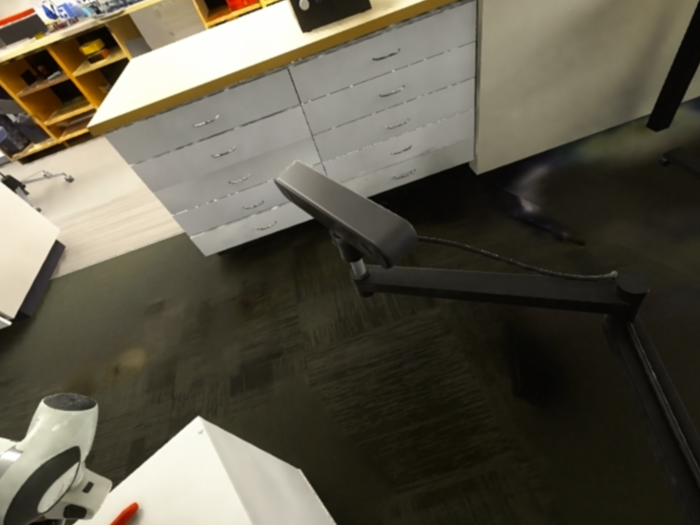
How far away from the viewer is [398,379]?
4.216 feet

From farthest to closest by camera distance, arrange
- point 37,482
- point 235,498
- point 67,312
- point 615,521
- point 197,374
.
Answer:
1. point 67,312
2. point 197,374
3. point 615,521
4. point 235,498
5. point 37,482

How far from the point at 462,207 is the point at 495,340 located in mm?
753

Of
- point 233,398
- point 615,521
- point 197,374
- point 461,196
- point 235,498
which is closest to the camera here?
point 235,498

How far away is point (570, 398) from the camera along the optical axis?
1.109 metres

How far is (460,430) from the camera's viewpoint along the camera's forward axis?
1127 mm

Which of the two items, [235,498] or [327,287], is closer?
[235,498]

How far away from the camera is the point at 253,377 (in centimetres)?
144.5

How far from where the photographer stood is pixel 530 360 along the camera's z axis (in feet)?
3.976

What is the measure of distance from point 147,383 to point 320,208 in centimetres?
165.0

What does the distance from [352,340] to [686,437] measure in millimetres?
1226

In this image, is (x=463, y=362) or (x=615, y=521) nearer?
(x=615, y=521)

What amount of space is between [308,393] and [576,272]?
117.7 centimetres

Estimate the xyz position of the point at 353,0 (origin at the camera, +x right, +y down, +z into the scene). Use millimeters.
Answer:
(12, -974, 1283)

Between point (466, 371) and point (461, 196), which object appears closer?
point (466, 371)

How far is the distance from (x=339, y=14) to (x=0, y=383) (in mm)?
2422

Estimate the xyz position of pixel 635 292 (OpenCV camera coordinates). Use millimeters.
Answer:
(235, 25, 282)

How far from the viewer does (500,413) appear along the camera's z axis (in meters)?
1.130

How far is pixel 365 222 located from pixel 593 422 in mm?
1193

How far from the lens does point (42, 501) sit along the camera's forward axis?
45.1 centimetres

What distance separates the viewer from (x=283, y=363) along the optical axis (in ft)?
4.754

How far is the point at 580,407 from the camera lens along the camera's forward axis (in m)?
1.085

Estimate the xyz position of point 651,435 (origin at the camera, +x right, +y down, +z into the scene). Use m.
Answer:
(0.234, 0.134, 0.264)
